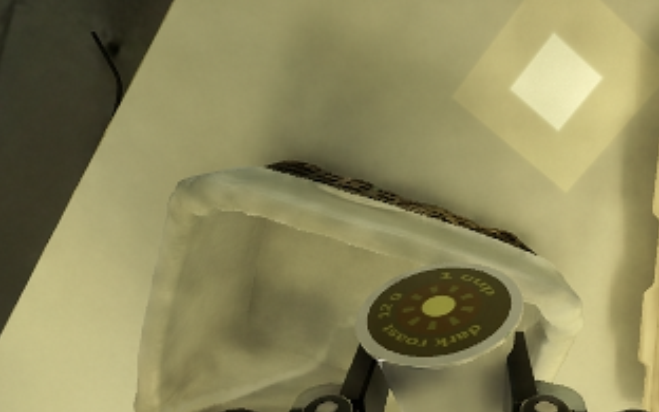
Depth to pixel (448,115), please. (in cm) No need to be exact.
Pixel (448,115) sits about 28 centimetres away.
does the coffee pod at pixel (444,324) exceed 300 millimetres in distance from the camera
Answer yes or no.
no
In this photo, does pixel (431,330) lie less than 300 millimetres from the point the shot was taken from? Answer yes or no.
yes
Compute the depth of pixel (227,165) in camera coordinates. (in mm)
It's about 319 millimetres away.
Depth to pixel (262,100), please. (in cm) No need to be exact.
Around 30 centimetres.
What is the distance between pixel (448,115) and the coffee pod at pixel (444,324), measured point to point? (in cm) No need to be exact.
My estimate is 17 centimetres.
